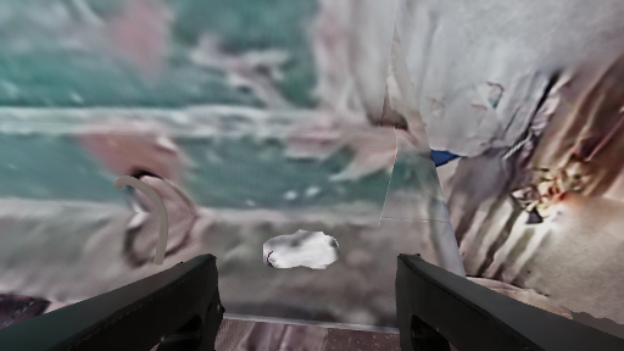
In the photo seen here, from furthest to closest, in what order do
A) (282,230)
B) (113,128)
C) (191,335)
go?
(282,230), (113,128), (191,335)

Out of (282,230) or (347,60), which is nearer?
(347,60)

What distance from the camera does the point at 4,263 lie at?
120 mm

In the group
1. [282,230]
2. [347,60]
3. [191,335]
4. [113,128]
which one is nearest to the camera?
[191,335]

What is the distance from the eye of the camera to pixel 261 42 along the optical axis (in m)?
0.081

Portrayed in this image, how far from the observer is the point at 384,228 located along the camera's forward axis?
0.128m

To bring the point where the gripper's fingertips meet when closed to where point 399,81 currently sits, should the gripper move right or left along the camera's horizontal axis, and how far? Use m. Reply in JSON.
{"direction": "right", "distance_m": 0.063}

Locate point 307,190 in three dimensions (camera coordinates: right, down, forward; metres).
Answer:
(-0.002, 0.006, 0.115)

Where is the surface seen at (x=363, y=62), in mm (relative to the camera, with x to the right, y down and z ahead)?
(14, -31, 83)

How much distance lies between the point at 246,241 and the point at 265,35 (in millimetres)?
79

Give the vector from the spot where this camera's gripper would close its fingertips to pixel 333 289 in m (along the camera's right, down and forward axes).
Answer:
(0.009, 0.016, 0.037)

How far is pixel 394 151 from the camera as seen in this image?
3.85 inches

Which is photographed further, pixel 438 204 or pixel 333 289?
pixel 438 204

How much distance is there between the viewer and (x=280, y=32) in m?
0.079

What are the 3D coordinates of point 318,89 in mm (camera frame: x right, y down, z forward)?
(2, -25, 90)

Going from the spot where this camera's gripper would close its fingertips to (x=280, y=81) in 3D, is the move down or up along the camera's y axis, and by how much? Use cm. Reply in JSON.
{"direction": "up", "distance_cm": 5.2}

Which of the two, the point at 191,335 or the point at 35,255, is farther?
the point at 35,255

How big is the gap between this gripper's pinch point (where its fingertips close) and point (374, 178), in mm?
47

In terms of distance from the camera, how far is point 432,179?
0.148m

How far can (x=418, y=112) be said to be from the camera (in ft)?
0.617

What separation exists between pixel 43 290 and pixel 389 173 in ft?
0.435

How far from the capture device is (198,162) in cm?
10.9

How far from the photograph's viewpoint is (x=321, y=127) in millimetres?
99

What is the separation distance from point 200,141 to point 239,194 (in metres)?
0.027

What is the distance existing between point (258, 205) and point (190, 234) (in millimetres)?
32

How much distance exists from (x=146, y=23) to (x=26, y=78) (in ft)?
0.164

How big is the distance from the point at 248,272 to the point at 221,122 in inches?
2.22
